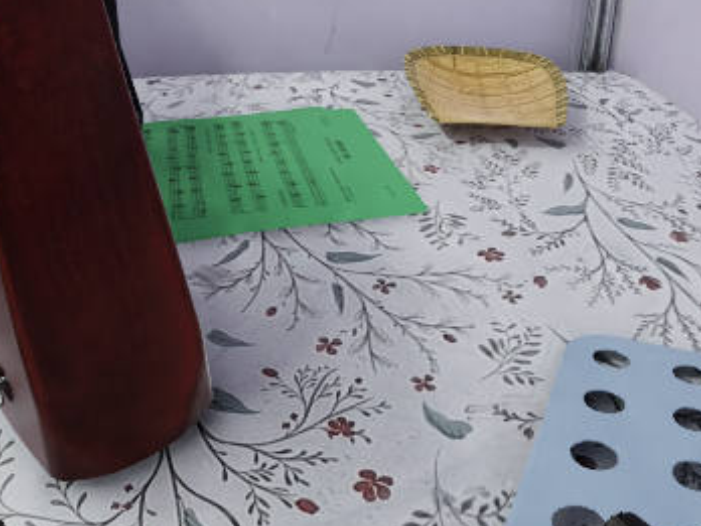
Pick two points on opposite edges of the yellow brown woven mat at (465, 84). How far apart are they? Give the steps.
True span ≈ 15.6 cm
Opposite edges: (409, 81), (567, 90)
Apparent span = √((567 − 409)² + (90 − 81)²) = 158 px
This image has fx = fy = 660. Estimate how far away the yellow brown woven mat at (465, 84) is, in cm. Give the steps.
Depth = focal length × true span ÷ apparent span = 660 × 15.6 ÷ 158 = 65.2 cm
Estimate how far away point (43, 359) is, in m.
0.218
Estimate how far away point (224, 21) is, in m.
0.784
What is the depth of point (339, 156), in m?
0.540
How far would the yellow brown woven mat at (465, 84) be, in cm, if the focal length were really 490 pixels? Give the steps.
Depth = focal length × true span ÷ apparent span = 490 × 15.6 ÷ 158 = 48.4 cm
